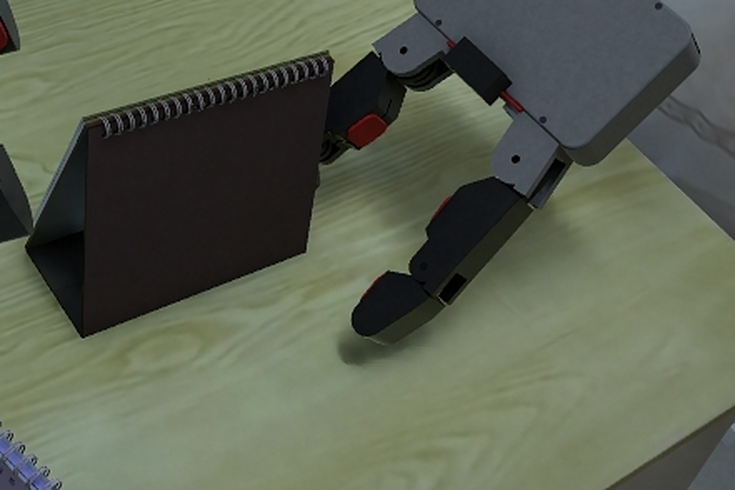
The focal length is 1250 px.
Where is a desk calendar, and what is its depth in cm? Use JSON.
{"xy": [145, 180], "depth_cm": 79.6}
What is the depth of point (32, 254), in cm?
87.2
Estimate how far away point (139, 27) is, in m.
1.08
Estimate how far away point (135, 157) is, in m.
0.78
